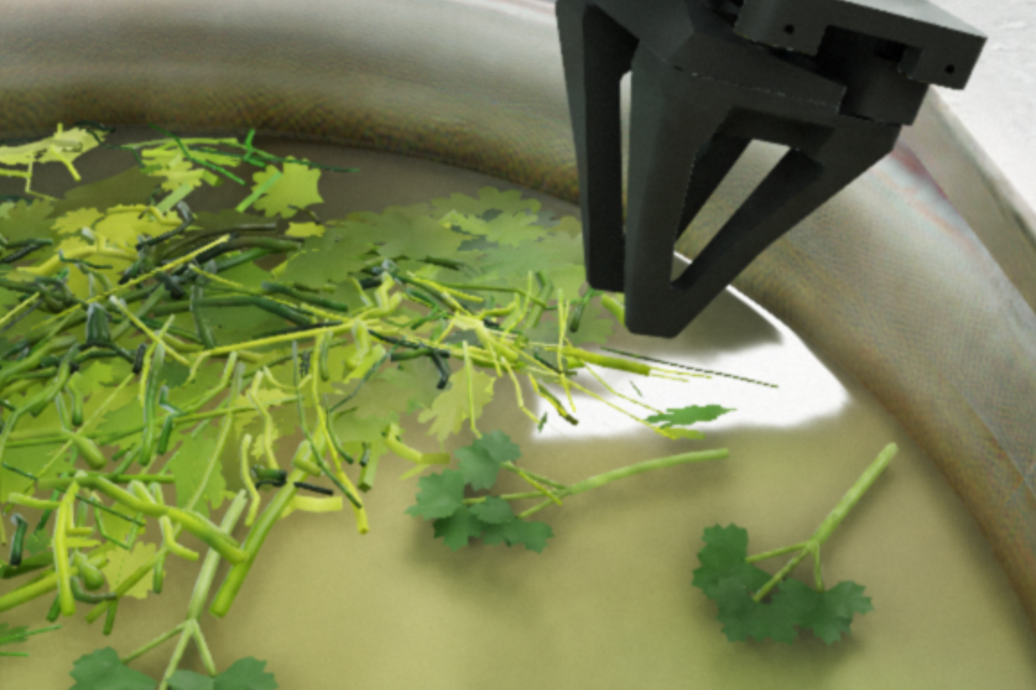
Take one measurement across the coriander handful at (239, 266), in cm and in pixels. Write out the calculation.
Real size ≈ 11.0 cm
Opposite edges: (45, 262), (372, 270)
Size in pixels = sqrt((372 - 45)^2 + (270 - 262)^2) = 327 px
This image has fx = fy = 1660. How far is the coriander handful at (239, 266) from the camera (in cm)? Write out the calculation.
Depth = focal length * real size / size in pixels = 1660 * 11.0 / 327 = 55.8 cm
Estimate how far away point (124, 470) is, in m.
0.47
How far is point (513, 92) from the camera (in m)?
0.60
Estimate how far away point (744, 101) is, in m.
0.37
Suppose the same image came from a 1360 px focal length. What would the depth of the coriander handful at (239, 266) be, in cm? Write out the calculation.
Depth = focal length * real size / size in pixels = 1360 * 11.0 / 327 = 45.7 cm
